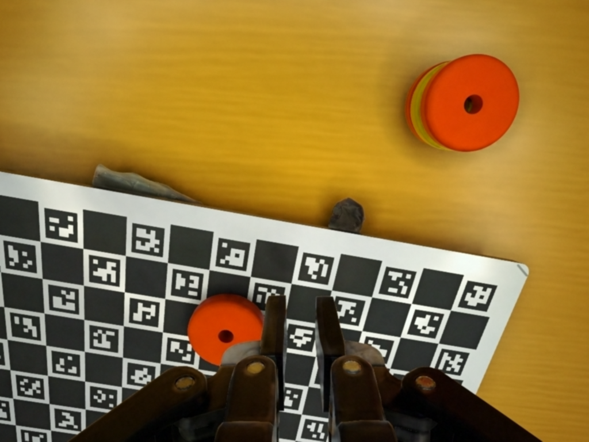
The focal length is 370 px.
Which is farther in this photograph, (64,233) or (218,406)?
(64,233)

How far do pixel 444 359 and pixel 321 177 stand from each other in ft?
0.375

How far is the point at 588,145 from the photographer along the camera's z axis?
18.0 cm

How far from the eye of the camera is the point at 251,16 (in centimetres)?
16.6

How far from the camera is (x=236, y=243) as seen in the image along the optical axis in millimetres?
172

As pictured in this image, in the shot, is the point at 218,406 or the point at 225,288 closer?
the point at 218,406

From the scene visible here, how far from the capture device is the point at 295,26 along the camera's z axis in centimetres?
16.7

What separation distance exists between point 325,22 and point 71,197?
13.9cm

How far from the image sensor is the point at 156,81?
173mm

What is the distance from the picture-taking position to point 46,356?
0.195 metres

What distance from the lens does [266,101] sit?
0.175 metres

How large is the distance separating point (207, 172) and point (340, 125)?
0.069 m

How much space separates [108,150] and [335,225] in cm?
11.7

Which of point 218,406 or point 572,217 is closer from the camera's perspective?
point 218,406

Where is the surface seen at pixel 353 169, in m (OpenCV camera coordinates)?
(0.029, -0.026, 0.184)

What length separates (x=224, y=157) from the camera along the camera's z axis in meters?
0.182

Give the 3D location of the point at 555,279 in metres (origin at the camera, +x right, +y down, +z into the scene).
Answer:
(0.141, 0.032, 0.199)
